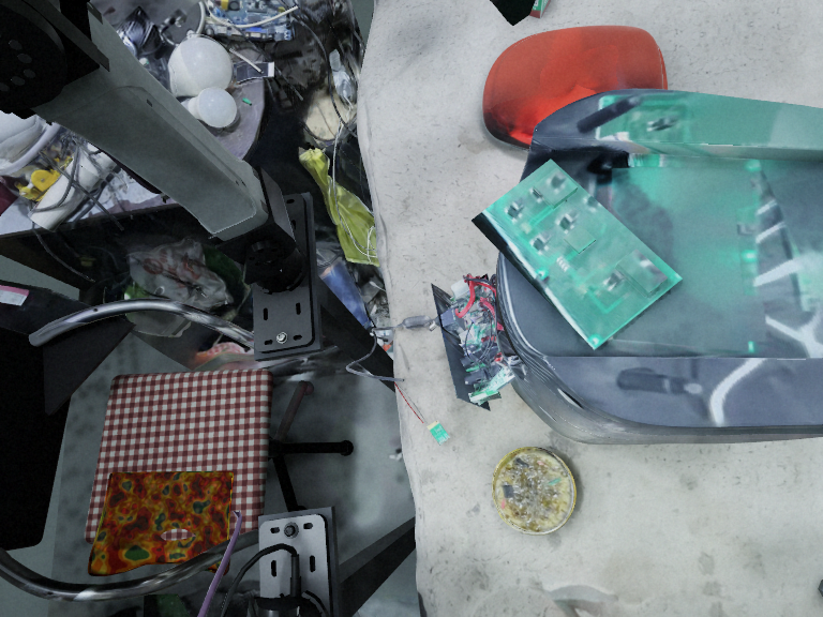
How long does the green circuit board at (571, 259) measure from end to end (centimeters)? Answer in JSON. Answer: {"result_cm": 11.5}
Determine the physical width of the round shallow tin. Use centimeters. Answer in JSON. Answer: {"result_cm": 8.0}
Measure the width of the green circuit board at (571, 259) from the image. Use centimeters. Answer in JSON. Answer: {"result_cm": 7.0}
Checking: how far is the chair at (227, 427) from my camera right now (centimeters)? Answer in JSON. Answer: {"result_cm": 101.4}
